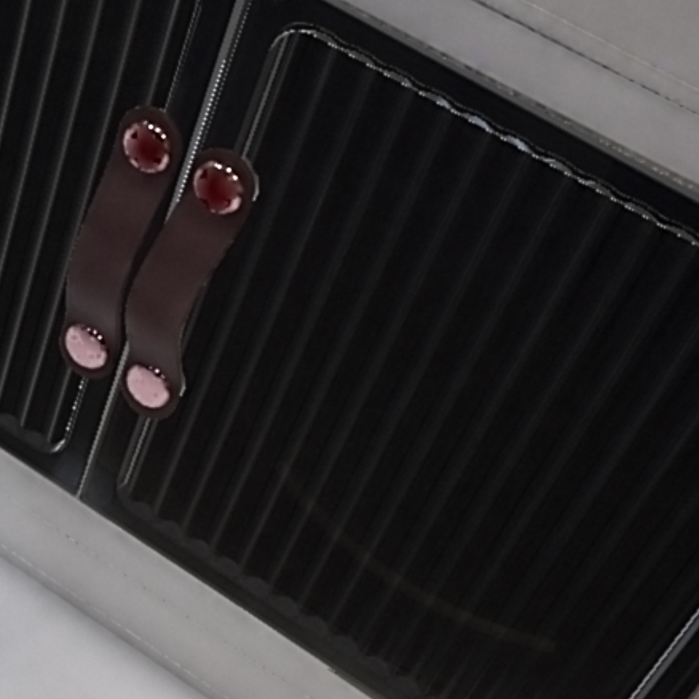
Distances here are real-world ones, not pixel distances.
how far away is the point at 481,45 from the point at 268,687
around 9.3 inches
Which is at less depth: the point at 268,687 or the point at 481,45?
the point at 481,45
Can you measure the point at 221,219 to the point at 506,21?
around 4.0 inches
For this image, determine the depth of the point at 171,138.
around 16.7 inches
